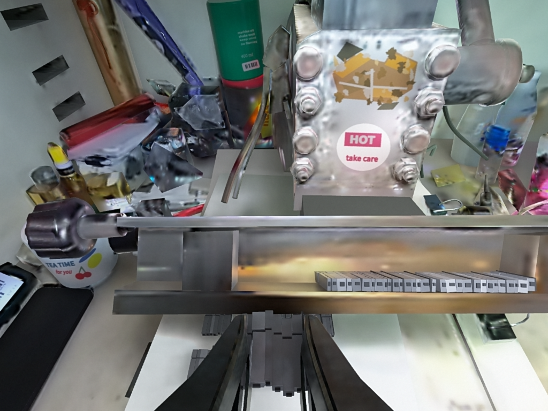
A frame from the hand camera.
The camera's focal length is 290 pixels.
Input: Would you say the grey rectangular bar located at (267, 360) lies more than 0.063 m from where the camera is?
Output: yes
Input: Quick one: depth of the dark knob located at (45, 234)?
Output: 0.134 m
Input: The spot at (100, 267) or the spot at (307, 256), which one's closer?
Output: the spot at (307, 256)
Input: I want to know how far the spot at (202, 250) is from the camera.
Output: 0.135 m
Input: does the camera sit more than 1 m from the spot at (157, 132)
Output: no
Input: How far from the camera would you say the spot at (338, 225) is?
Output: 0.135 m
